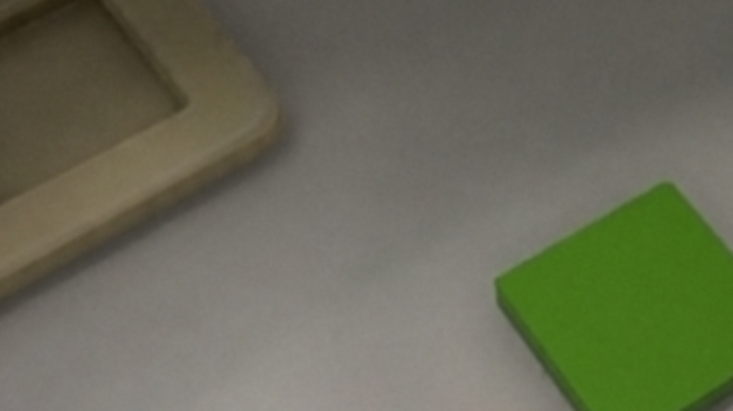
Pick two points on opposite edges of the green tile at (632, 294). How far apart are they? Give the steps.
True size ≈ 2.5 cm
Edge pixels: (587, 226), (709, 410)
Size in the image = sqrt((709 - 587)^2 + (410 - 226)^2) = 221 px
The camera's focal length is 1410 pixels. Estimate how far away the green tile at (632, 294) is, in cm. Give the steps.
Depth = focal length * true size / size in the image = 1410 * 2.5 / 221 = 16.0 cm
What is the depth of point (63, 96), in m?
0.178
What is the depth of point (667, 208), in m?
0.164
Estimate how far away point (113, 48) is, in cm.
18.2
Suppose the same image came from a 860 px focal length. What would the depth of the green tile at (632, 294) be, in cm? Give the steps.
Depth = focal length * true size / size in the image = 860 * 2.5 / 221 = 9.7 cm
